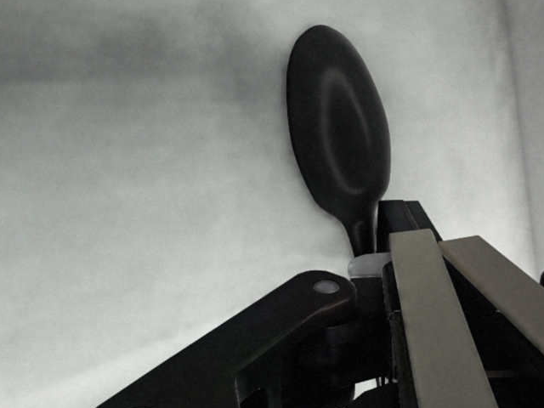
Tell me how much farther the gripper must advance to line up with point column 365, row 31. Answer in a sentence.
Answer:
In the gripper's forward direction, the gap from the tips to point column 365, row 31 measures 1.2 inches.
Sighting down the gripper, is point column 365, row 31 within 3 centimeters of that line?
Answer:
no
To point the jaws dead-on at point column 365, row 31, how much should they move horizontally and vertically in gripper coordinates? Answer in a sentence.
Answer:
Aligning the claw with point column 365, row 31 in the end effector's frame takes 0.3 inches to the left and 2.0 inches up.
